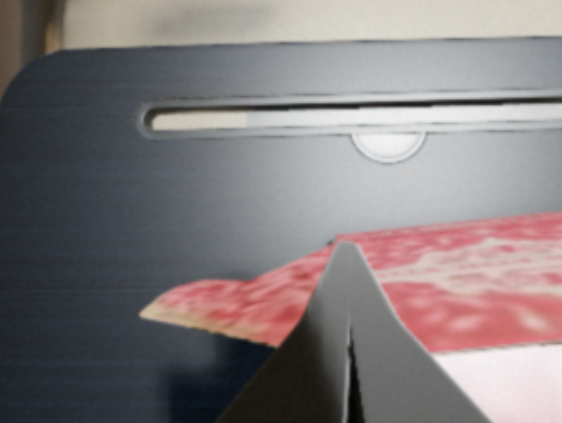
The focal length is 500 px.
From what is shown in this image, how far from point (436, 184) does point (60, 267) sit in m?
0.26

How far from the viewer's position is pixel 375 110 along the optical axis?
34.0 cm

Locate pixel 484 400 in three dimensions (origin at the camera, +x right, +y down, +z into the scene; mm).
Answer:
(42, 39, 104)

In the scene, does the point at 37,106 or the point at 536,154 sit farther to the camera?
the point at 37,106

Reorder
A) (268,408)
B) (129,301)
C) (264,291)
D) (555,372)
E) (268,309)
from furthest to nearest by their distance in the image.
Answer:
1. (129,301)
2. (264,291)
3. (268,309)
4. (555,372)
5. (268,408)

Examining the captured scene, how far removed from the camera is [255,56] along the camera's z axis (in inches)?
13.21

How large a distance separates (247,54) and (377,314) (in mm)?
290

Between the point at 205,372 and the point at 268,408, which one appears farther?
the point at 205,372

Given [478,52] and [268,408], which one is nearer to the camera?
[268,408]

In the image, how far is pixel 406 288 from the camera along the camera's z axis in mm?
156

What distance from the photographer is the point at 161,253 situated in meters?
0.34

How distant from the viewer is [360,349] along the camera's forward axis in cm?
6.9

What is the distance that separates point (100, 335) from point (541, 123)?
324mm

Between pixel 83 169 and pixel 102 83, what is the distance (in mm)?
61

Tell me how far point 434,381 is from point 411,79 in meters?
0.29

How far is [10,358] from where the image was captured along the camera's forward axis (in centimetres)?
35.2

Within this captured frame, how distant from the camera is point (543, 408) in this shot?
10.3 cm

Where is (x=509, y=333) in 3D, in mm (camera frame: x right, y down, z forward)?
(51, 27, 111)

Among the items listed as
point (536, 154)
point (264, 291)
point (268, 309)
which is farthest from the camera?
point (536, 154)

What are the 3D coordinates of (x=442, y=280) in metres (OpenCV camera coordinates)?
(0.052, 0.022, 0.158)

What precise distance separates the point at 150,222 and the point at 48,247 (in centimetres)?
7.1

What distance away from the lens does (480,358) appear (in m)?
0.10

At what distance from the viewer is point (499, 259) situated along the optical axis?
0.17 m
